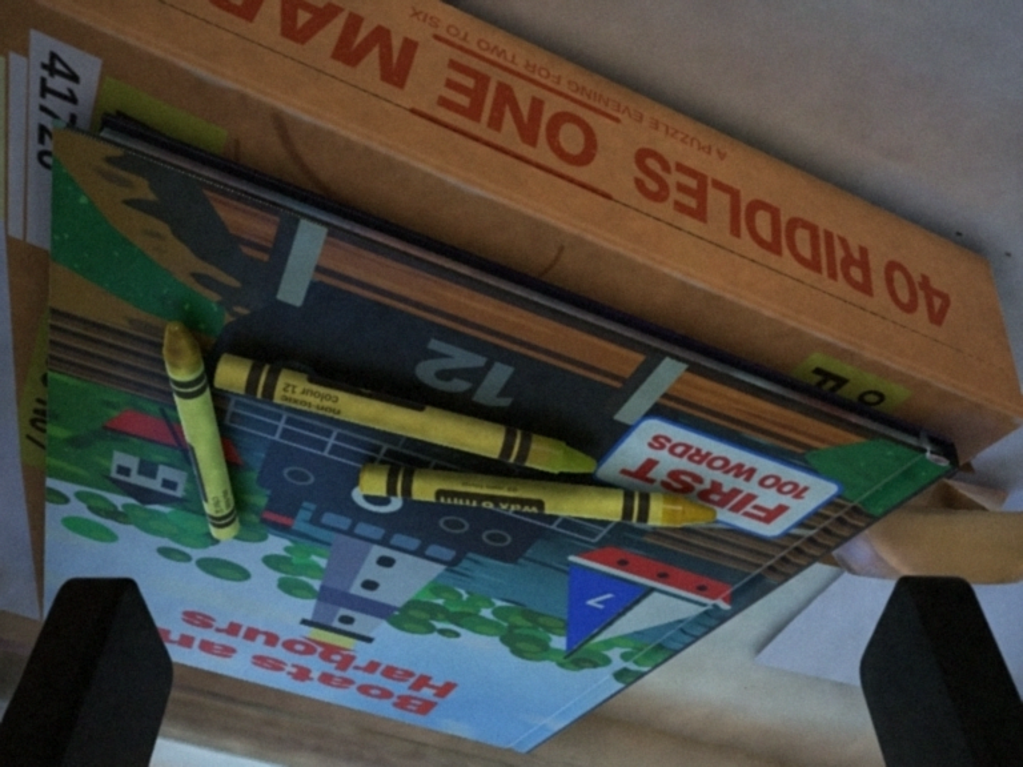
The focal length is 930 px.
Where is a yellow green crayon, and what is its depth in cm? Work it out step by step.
Location: (518, 449)
Edges: (215, 369), (596, 466)
Size in pixels = √((596 - 215)² + (466 - 369)²) = 393 px
Physical size ≈ 9.1 cm
Distance from the camera = focal length × physical size / size in pixels = 930 × 9.1 / 393 = 21.5 cm
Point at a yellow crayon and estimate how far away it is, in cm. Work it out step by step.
Location: (488, 494)
Edges: (359, 478), (716, 515)
Size in pixels = √((716 - 359)² + (515 - 478)²) = 359 px
Physical size ≈ 9.1 cm
Distance from the camera = focal length × physical size / size in pixels = 930 × 9.1 / 359 = 23.6 cm
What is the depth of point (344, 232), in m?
0.18
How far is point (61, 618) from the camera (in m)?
0.10
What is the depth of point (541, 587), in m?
0.28
